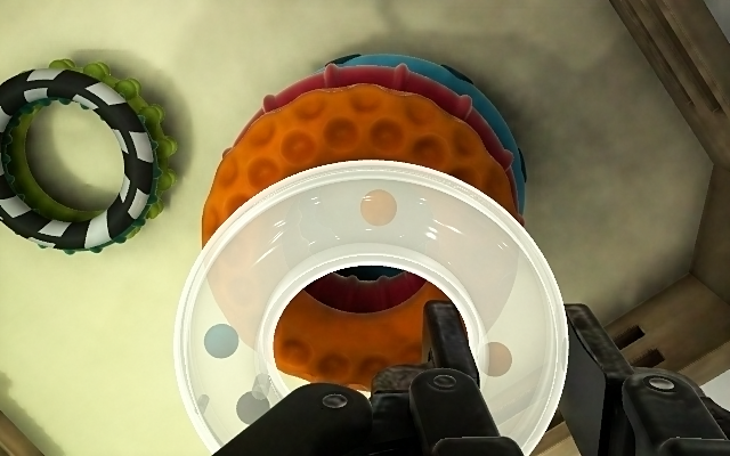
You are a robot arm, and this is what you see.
Prompt: Is the gap between the camera and the clear ring at 525,382 smaller than 100 millimeters? Return a boolean.
Response: False

Prompt: Which one is more in the foreground, point 294,450 or point 729,15?
Response: point 294,450

Prompt: distance from point 363,448 to the clear ring at 525,382 in mm? Number only.
Response: 48

Prompt: Would you say point 497,454 or point 645,225 is farther from the camera?
Response: point 645,225

Prompt: How far back from the lens is point 32,53 in mm? Number only.
Response: 263

